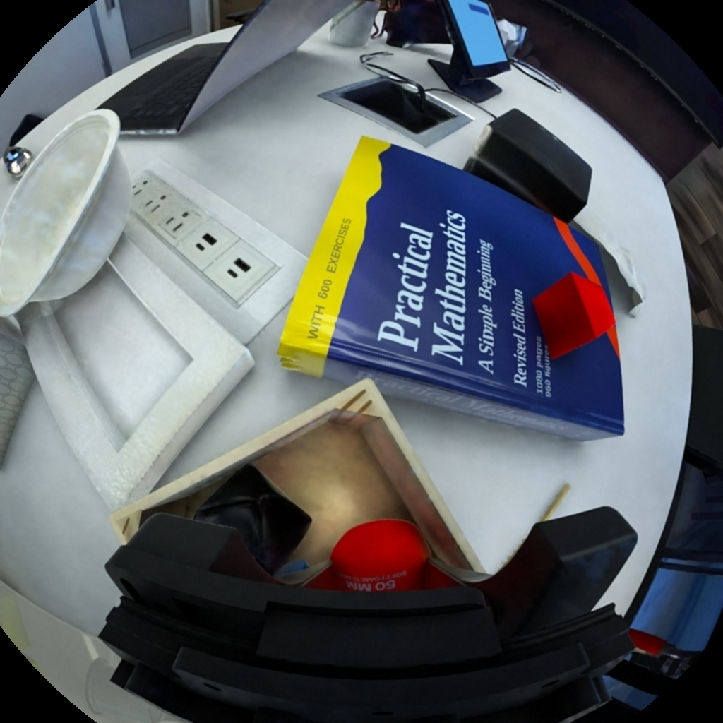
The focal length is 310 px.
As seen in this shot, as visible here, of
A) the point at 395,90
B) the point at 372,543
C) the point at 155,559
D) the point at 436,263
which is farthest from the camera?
the point at 395,90

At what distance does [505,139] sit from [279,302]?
0.242 meters

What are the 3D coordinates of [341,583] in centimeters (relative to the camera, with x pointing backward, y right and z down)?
(-11.6, -0.9, 10.2)

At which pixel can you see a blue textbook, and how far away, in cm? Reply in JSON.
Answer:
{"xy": [381, 286], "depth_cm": 15.6}

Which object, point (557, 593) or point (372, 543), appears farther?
point (372, 543)

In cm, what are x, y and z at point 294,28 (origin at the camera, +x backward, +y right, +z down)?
(-20.4, -7.9, -39.3)

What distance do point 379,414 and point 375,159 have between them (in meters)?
0.179

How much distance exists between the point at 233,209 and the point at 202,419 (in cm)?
16.1

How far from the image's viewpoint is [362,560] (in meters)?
0.117

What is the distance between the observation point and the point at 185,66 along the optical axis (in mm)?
266

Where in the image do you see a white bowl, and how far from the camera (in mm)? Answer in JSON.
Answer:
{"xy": [70, 183], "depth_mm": 144}

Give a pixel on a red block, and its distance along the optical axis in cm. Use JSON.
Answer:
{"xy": [580, 303], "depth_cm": 13.9}

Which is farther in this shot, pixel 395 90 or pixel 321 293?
pixel 395 90

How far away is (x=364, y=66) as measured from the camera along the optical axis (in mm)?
338

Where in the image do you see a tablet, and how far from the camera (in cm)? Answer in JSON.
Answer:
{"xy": [481, 54], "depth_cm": 28.4}

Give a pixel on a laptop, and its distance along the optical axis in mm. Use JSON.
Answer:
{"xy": [154, 108], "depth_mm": 222}

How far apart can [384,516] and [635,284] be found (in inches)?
12.46

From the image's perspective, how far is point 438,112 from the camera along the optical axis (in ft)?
1.028

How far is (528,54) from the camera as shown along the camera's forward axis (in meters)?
0.596

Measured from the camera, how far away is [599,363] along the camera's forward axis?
6.96 inches

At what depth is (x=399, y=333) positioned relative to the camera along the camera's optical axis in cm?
14.9

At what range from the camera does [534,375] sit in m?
0.159
